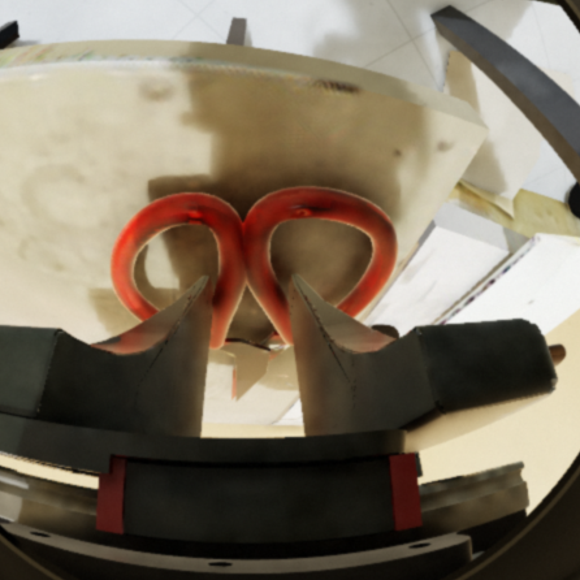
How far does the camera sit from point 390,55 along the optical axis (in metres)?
0.622

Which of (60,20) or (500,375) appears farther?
(60,20)

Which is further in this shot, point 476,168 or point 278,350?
point 476,168

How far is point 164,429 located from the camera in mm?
78

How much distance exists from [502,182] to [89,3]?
3.625ft

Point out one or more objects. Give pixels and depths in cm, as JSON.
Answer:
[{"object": "red handled scissors", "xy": [254, 264], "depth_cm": 12.1}]

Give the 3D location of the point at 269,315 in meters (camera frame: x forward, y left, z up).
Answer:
(0.153, 0.009, -0.011)

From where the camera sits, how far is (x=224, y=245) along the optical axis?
0.112m

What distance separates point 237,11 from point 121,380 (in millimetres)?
725

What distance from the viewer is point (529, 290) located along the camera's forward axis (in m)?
0.170

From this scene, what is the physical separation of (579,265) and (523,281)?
0.126 ft

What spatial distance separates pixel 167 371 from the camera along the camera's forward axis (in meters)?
0.082

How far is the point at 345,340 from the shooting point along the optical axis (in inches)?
3.13

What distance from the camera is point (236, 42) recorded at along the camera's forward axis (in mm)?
457

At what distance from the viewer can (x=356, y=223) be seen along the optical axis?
0.107m

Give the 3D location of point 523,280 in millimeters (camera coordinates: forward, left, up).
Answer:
(160, -122, 4)

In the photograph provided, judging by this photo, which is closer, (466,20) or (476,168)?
(466,20)

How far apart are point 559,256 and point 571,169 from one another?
30.3 centimetres
